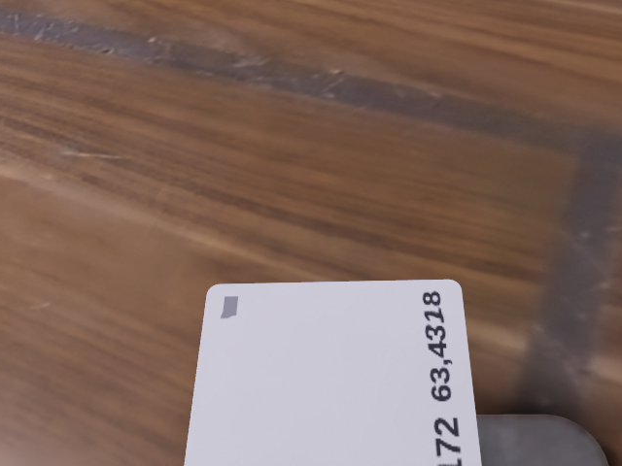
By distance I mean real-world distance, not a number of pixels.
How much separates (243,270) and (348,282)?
3.78 inches

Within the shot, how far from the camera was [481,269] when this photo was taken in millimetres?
207

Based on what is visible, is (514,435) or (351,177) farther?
(351,177)

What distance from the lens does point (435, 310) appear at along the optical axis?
0.12 metres

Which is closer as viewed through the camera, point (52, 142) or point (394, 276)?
point (394, 276)

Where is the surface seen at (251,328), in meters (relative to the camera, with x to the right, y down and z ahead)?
(-0.012, 0.020, 0.125)

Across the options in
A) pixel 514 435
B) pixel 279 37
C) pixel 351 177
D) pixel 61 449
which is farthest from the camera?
pixel 279 37

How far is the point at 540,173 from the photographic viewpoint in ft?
0.74

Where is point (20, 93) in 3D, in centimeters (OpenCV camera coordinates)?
(-13.8, -6.6, 29.1)

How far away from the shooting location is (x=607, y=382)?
0.18 metres

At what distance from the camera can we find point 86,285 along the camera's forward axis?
0.734ft

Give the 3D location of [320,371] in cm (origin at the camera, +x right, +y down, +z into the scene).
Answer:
(0.2, 2.7, 11.9)

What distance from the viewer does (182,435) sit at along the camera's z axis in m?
0.19

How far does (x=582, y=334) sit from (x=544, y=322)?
12 mm

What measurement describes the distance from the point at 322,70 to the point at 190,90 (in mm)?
61

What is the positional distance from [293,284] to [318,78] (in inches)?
6.42

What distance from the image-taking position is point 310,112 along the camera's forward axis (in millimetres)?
260

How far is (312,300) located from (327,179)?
11.6 centimetres

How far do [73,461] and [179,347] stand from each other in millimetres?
46

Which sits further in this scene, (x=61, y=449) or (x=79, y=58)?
(x=79, y=58)

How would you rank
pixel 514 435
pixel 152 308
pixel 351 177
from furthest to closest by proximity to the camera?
pixel 351 177, pixel 152 308, pixel 514 435

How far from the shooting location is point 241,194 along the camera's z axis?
23.9 centimetres

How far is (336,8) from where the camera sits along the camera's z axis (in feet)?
0.98
